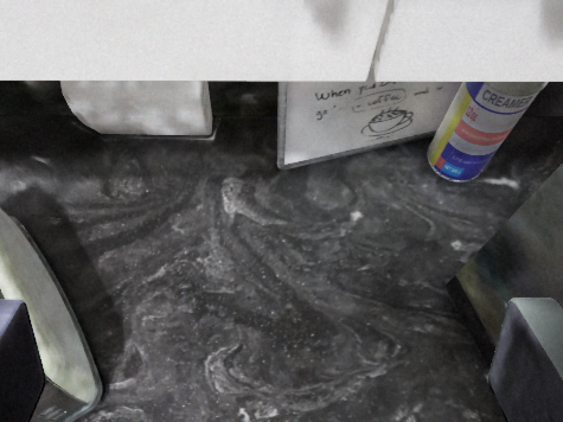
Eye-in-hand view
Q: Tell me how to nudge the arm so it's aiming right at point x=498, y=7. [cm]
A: Right: 8.3 centimeters, then up: 3.8 centimeters.
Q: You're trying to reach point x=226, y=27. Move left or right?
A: Left.
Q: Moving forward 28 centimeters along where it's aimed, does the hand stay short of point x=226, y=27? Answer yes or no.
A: No.
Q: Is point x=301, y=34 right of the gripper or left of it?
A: Right.
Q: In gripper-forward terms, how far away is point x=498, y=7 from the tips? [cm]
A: 12.0 centimeters.
